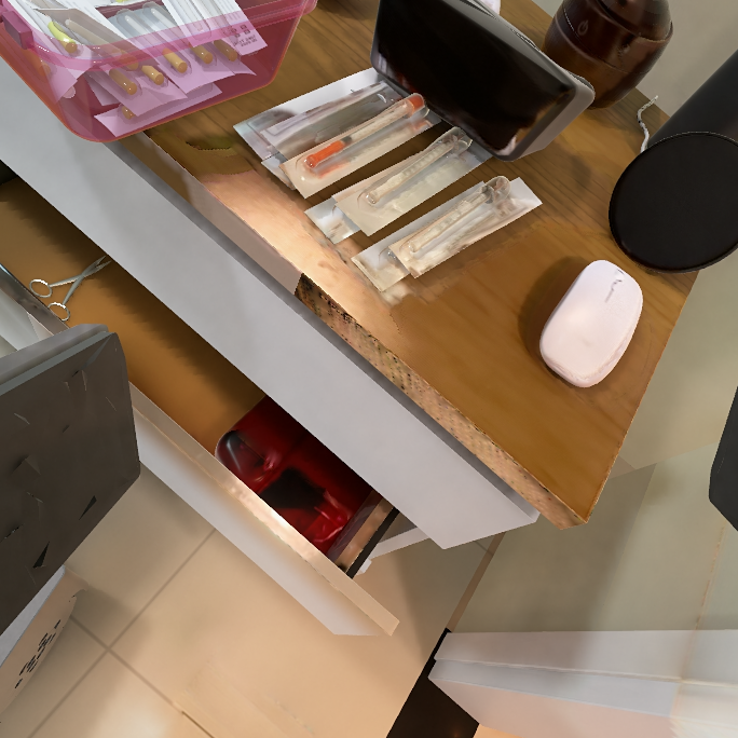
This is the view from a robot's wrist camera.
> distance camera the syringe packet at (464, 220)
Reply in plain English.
35.6 centimeters, roughly.
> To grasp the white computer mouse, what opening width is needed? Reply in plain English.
Somewhere near 5.3 centimeters.
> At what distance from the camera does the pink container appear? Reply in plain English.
Estimated at 26.6 centimeters.
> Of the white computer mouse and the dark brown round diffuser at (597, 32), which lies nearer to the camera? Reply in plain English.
The white computer mouse.
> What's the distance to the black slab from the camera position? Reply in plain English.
Depth: 35.3 centimeters.
